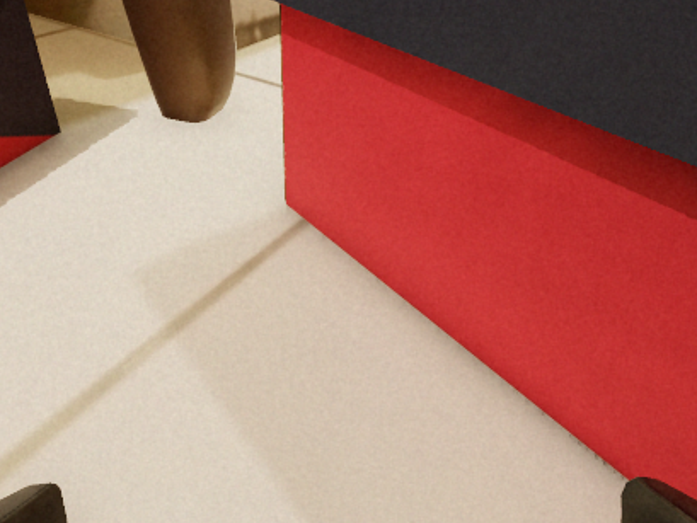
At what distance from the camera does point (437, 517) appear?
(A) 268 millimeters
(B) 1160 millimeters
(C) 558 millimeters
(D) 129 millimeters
D

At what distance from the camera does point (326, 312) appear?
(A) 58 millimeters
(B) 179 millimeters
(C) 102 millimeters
B

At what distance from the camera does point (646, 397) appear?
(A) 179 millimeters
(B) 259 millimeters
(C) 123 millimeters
C

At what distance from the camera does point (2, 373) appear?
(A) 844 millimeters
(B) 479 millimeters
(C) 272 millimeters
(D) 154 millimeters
D

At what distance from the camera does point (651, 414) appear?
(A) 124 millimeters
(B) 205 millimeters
A

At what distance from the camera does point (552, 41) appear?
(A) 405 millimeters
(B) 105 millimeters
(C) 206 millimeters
B

